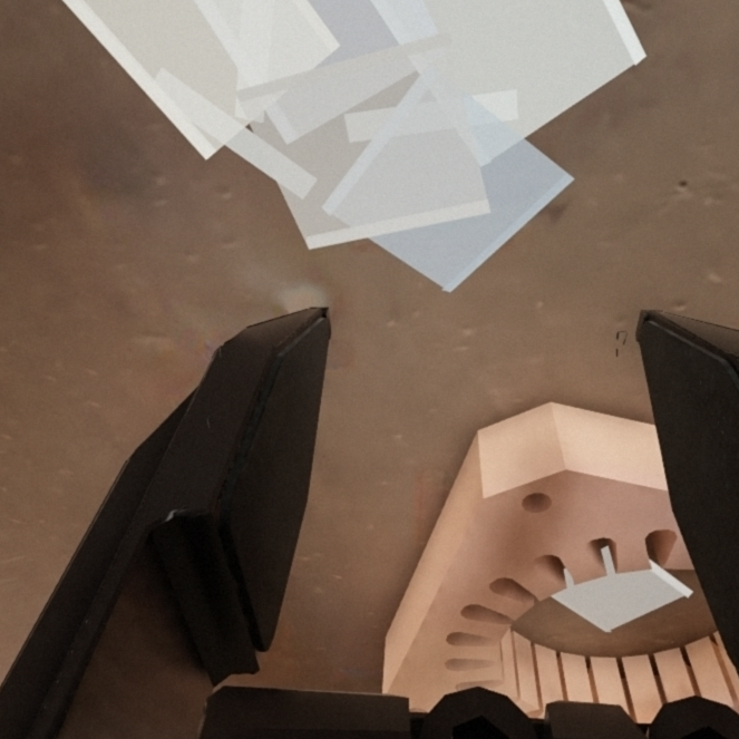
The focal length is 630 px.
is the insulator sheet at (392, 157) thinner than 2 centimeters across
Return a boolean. false
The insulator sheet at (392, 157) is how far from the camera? Roughly 10.9 centimeters from the viewpoint.
